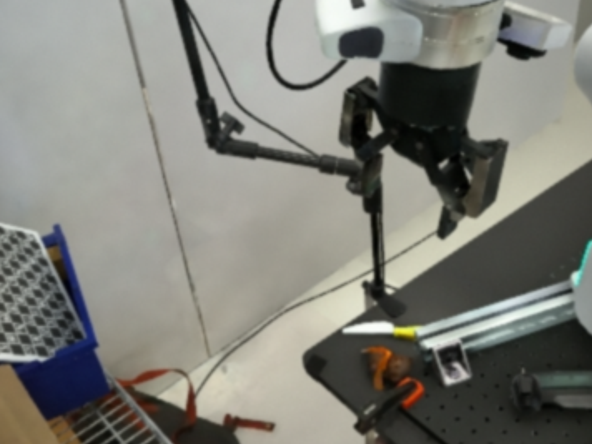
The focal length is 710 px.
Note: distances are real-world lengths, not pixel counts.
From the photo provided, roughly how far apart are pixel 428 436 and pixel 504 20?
0.560 meters

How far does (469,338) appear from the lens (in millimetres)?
958

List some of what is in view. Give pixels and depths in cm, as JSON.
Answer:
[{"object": "toy knife", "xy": [358, 330], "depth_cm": 104.1}, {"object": "dark elongated block", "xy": [539, 383], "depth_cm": 88.9}]

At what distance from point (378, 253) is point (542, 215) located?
0.355 m

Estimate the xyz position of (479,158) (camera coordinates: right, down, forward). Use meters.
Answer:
(0.137, -0.047, 0.535)

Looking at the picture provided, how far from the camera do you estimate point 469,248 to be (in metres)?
1.169

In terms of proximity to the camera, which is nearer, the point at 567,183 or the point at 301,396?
the point at 567,183

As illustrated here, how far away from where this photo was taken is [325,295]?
7.270 ft

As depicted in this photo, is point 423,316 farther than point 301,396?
No

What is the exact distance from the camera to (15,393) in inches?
33.87

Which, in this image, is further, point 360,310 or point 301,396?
point 360,310

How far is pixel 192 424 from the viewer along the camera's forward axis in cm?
166.7

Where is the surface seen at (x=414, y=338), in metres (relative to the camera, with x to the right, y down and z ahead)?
(0.168, 0.165, 1.013)

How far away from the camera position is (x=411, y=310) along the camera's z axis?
3.508 feet

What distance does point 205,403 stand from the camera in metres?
1.928

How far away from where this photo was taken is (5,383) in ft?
2.793

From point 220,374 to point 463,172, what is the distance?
1.531 m

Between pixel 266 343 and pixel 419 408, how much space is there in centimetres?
119.9
